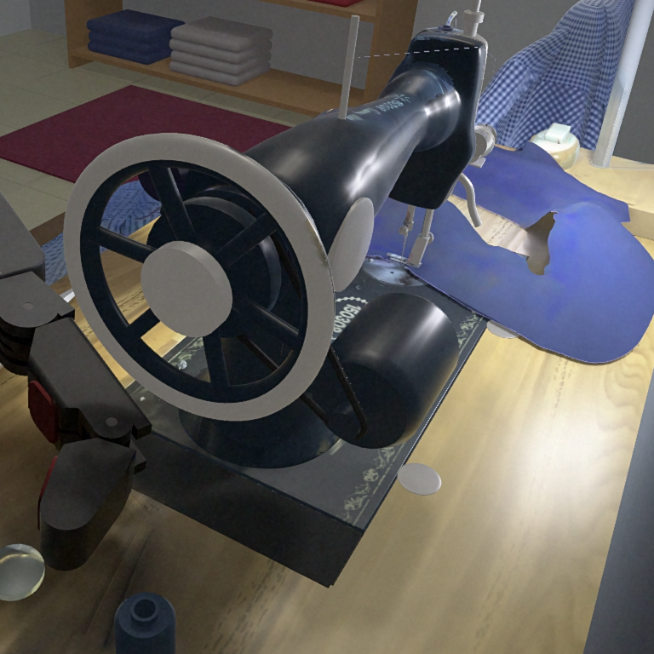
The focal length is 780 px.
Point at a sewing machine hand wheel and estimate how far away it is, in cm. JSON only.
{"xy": [234, 255], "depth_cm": 33.1}
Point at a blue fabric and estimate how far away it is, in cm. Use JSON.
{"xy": [585, 312], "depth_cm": 60.8}
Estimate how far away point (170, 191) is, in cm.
33.1
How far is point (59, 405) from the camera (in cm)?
39.9
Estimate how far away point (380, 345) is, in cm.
38.5
